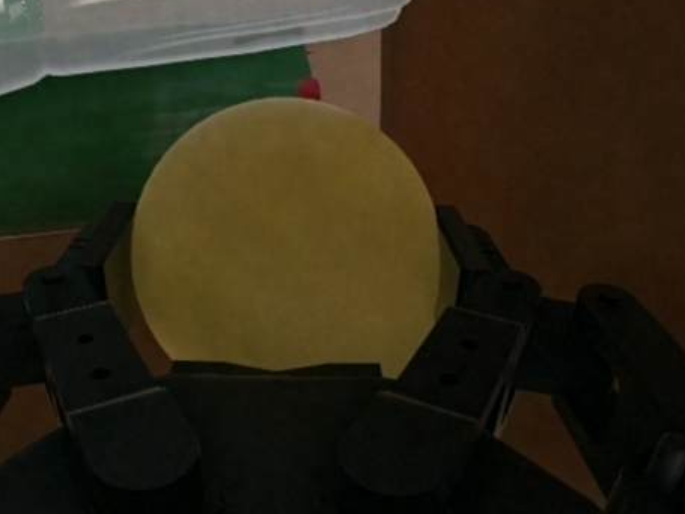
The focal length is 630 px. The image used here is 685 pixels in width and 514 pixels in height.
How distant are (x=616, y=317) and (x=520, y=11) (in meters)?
0.091

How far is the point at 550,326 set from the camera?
0.110 metres

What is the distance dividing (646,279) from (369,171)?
2.55 inches

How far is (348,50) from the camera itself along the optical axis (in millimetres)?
247

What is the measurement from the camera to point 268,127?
0.408 feet

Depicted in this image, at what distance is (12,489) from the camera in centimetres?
6.3

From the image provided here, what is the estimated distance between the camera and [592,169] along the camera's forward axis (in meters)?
0.136

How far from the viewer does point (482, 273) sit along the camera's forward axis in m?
0.116

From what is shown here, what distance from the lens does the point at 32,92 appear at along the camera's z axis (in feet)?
0.535

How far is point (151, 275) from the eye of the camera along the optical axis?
0.409 feet

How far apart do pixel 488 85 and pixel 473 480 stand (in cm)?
13.3

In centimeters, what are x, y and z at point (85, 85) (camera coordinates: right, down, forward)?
(-7.5, -5.0, 16.7)

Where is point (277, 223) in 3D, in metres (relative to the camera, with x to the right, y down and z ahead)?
(-0.012, -0.006, 0.112)

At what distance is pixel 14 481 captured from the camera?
0.064 meters

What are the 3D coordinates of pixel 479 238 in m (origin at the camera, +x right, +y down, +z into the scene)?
(0.032, -0.004, 0.142)
